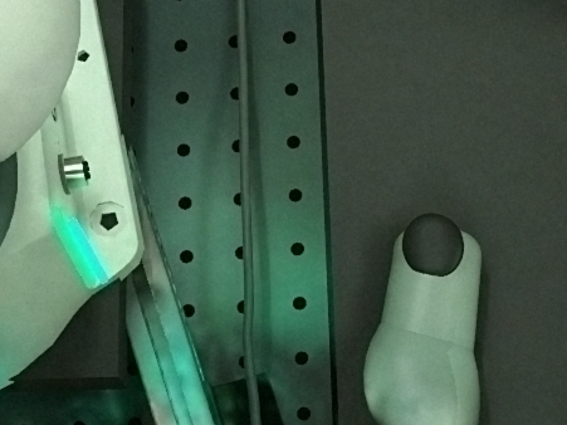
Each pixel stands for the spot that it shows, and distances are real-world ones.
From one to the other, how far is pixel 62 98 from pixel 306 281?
0.137 meters

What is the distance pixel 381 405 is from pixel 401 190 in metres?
0.114

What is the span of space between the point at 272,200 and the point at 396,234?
5.9 cm

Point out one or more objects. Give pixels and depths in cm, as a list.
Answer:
- white gadget (424,343): 134.5 cm

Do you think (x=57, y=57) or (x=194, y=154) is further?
(x=194, y=154)

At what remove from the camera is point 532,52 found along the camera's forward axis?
1.411 metres

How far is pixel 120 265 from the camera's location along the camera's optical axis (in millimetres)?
1345

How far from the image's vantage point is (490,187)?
139.6cm

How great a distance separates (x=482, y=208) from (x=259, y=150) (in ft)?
0.345

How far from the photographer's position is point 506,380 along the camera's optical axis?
1371mm

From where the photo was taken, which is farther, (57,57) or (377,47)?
(377,47)

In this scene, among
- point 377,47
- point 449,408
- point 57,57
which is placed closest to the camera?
point 57,57

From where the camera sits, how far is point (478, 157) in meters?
1.401

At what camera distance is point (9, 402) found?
1.387 metres

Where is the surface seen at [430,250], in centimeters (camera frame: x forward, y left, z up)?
(135.8, -6.5, -1.7)

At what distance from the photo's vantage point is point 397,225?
54.99 inches

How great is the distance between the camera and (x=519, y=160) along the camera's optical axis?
1398mm

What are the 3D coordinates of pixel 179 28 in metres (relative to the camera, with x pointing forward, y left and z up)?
(1.426, 0.049, 0.086)
